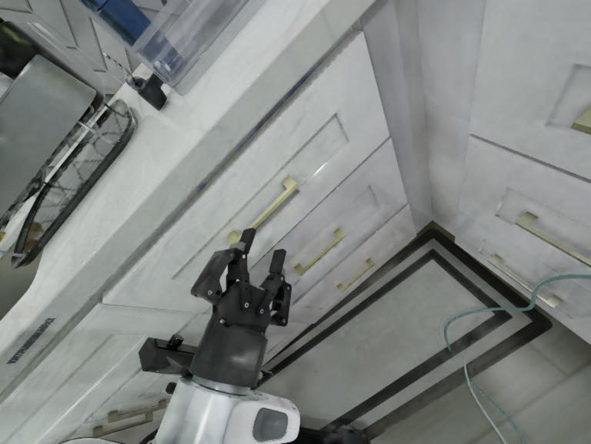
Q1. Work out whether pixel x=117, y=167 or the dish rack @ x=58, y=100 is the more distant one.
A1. Pixel x=117, y=167

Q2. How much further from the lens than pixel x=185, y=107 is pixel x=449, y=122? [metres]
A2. About 0.088 meters

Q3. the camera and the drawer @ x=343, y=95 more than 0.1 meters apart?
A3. Yes

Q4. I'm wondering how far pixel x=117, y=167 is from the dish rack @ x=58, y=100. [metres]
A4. About 0.103 meters

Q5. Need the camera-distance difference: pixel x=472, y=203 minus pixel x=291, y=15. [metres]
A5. About 0.230 meters

